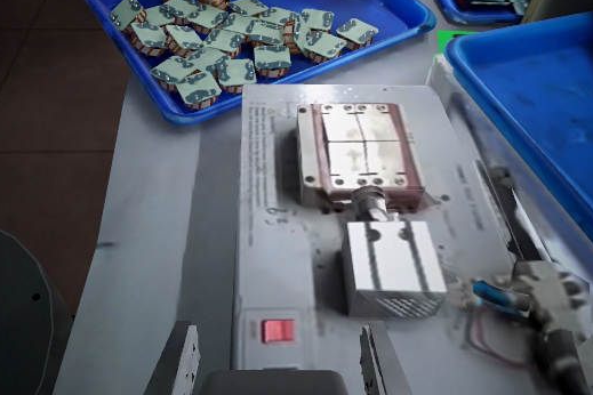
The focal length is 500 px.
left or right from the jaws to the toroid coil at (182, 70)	Left
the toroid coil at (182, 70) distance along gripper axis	36.0 cm
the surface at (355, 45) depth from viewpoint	53.8 cm
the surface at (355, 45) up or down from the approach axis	Up
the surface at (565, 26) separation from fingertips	44.2 cm
